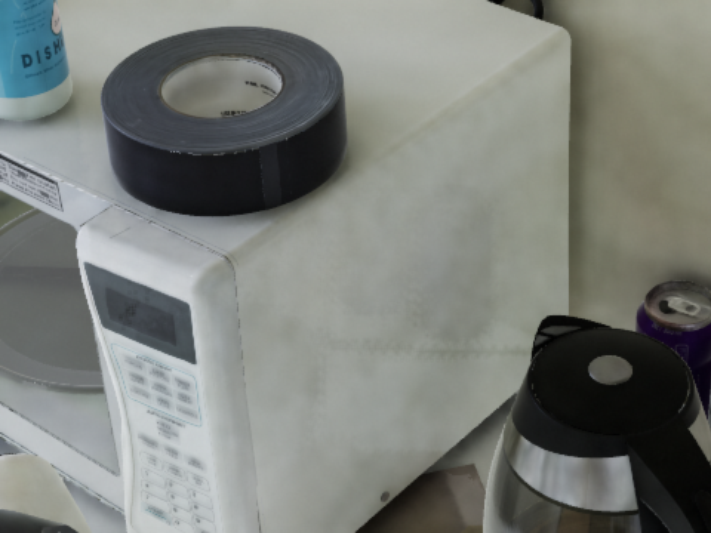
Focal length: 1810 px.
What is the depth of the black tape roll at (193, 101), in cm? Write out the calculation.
Physical size ≈ 15.0 cm
Edge pixels: (105, 129), (346, 113)
Apparent size = sqrt((346 - 105)^2 + (129 - 113)^2) = 242 px
Distance from the camera = focal length * physical size / apparent size = 1810 * 15.0 / 242 = 112.2 cm
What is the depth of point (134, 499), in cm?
123.0
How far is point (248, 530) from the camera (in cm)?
119.6
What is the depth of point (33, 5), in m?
1.165
